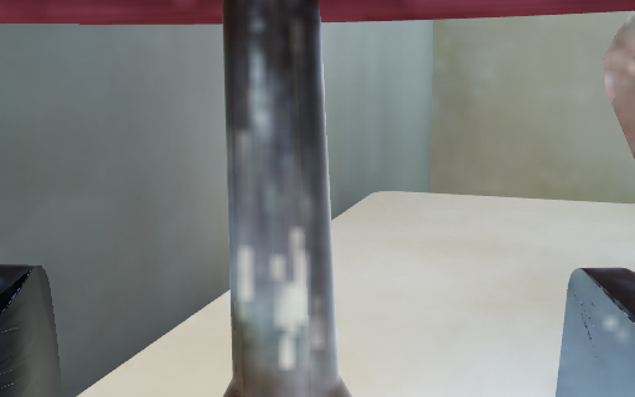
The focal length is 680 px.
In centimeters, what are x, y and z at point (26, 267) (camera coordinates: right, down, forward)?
(-3.2, 0.8, 7.4)

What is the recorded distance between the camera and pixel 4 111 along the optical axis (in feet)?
0.954

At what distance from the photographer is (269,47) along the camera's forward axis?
8.6 centimetres

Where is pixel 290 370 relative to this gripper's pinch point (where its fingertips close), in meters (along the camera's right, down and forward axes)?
(-0.003, 0.008, 0.009)

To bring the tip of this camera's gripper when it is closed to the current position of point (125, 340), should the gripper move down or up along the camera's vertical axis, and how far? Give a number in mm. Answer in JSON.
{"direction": "down", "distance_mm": 65}

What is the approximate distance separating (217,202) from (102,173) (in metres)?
0.131

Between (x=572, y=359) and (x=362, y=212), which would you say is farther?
(x=362, y=212)

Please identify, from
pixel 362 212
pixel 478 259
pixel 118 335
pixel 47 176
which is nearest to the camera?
pixel 47 176

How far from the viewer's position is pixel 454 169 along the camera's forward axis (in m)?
1.245

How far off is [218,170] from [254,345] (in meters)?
0.391

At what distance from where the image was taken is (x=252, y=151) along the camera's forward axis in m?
0.089

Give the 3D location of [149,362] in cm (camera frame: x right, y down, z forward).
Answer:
(-9.3, 9.1, 37.4)

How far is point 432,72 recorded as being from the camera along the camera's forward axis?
1.223 m

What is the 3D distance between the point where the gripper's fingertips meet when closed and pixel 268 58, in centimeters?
3.4

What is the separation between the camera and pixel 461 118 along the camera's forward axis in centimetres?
122.2

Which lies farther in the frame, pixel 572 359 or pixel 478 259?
pixel 478 259

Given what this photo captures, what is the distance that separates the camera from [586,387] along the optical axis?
0.238ft

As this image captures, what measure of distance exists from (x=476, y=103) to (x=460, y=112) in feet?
0.106

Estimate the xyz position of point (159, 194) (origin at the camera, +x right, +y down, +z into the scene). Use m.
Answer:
(-0.096, -0.003, 0.408)

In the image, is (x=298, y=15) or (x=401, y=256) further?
(x=401, y=256)

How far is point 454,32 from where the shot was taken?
1.195 metres

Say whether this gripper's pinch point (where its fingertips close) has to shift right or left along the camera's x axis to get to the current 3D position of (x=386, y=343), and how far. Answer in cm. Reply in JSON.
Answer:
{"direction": "right", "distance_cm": 4.1}

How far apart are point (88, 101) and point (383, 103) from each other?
0.605 m

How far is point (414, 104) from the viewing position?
1.096 metres

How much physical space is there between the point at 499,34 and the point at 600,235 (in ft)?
2.121

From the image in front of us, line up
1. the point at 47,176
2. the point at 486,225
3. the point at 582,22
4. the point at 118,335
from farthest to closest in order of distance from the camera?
the point at 582,22 > the point at 486,225 > the point at 118,335 > the point at 47,176

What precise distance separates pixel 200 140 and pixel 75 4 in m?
0.343
